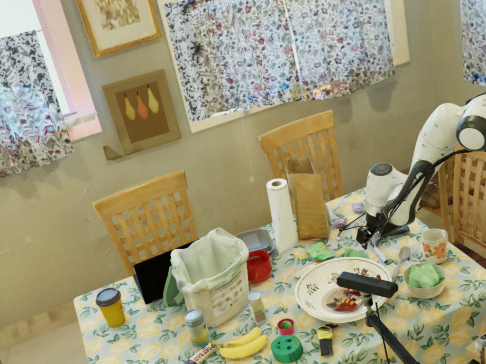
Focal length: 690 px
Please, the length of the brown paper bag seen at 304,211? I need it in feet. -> 1.1
